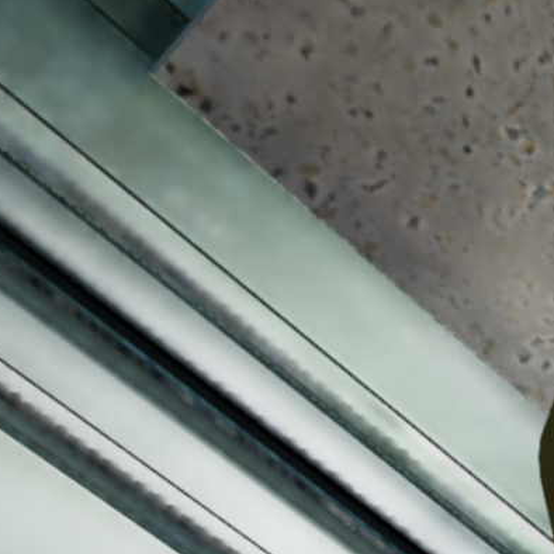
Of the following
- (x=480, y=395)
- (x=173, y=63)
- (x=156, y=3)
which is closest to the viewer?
(x=173, y=63)

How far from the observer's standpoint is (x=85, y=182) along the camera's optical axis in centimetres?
15.9

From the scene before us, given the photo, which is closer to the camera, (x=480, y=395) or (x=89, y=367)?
(x=89, y=367)

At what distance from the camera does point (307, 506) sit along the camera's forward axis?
15.7cm

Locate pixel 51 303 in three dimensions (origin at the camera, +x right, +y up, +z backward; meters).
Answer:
(-0.039, -0.004, -0.144)

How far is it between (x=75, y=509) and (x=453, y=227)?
8.1cm

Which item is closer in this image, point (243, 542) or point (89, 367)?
point (89, 367)

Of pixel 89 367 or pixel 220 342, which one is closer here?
pixel 89 367

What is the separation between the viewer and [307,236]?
6.32 inches

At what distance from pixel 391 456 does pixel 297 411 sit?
0.029m

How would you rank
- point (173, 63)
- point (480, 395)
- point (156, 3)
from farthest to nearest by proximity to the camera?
point (480, 395)
point (156, 3)
point (173, 63)

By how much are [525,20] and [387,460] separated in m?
0.090

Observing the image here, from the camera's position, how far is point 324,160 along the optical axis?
0.139 meters

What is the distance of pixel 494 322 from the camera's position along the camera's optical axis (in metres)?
0.152

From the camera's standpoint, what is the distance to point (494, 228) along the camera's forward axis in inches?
5.80

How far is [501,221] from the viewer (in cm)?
14.7

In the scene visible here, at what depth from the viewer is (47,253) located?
5.98 inches

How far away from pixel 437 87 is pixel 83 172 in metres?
0.067

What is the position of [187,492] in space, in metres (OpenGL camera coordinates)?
(-0.016, -0.038, -0.149)

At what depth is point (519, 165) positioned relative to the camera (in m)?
0.145

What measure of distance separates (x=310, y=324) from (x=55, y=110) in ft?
0.204

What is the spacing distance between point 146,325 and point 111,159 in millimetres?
32

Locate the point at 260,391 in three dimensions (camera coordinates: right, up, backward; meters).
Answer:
(-0.003, -0.022, -0.167)
